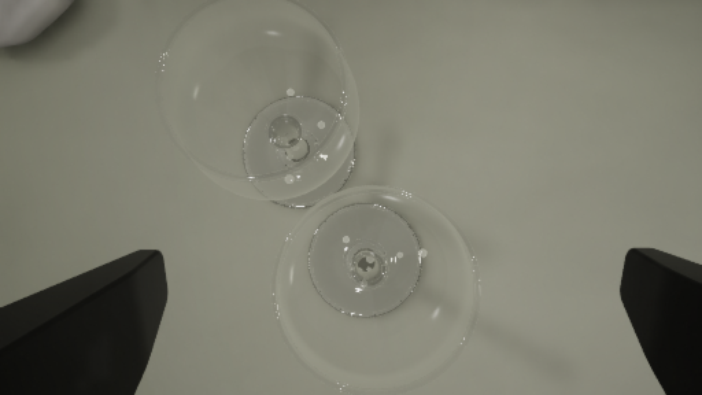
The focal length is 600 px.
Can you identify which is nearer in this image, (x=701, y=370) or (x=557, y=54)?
(x=701, y=370)

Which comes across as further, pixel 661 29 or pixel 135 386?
pixel 661 29

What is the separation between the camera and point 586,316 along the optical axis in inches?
11.40

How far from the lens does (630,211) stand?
0.958 feet

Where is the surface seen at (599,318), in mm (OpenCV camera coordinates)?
(121, 59, 289)

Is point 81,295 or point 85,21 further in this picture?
point 85,21

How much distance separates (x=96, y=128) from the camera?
0.295 meters

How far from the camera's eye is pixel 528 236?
29.2 cm

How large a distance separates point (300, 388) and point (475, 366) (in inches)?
3.34

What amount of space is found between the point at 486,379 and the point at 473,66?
153mm

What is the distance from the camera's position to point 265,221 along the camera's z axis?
29.2 centimetres

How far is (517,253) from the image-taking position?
29.1 centimetres

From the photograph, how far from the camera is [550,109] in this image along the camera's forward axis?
0.967ft

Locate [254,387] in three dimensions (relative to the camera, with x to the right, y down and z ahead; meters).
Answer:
(-0.047, 0.092, 0.288)

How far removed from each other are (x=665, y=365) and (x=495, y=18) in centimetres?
23.3

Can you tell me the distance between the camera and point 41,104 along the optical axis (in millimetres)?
296

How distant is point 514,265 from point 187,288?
0.160 metres
